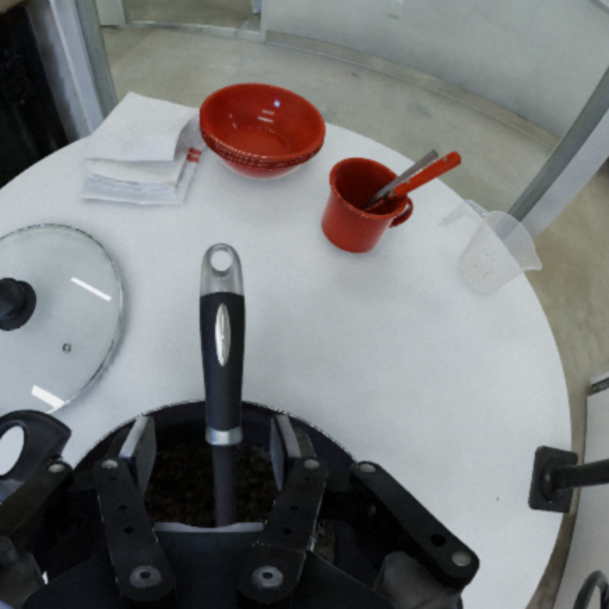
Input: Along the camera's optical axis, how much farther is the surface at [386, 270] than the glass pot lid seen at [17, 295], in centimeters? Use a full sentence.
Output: The surface at [386, 270] is farther from the camera than the glass pot lid seen at [17, 295] by 16.1 cm.
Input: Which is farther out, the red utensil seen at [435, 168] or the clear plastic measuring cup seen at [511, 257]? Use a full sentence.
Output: When the red utensil seen at [435, 168] and the clear plastic measuring cup seen at [511, 257] are compared by camera distance, the farther is the clear plastic measuring cup.
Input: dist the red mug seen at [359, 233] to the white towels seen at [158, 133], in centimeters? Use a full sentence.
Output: Between the red mug seen at [359, 233] and the white towels seen at [158, 133], the distance is 28.3 cm.
